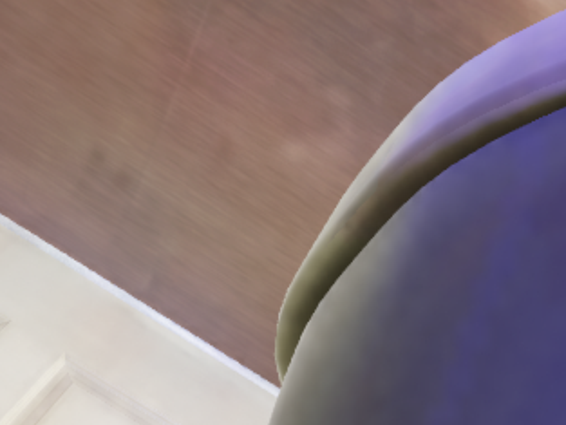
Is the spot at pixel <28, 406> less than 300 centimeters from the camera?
yes

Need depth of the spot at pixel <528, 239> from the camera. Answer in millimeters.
It's roughly 83 millimeters from the lens.

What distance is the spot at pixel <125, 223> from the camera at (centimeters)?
The depth is 161.0 centimeters.

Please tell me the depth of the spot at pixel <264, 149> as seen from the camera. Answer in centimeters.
That's 143.7 centimeters.

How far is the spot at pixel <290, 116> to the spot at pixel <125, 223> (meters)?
Approximately 0.405 meters.

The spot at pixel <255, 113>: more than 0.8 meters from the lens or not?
yes

